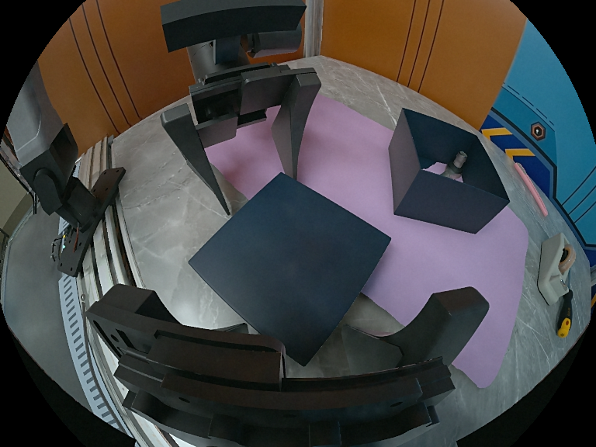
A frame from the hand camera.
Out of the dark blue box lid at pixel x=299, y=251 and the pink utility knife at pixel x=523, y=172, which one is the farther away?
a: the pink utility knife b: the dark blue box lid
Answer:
a
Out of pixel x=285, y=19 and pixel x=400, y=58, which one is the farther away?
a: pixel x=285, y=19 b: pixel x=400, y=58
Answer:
b
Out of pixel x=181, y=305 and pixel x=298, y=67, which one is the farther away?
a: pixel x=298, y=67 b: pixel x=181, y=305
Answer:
a
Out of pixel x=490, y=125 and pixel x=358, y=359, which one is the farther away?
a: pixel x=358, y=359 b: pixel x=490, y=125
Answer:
b
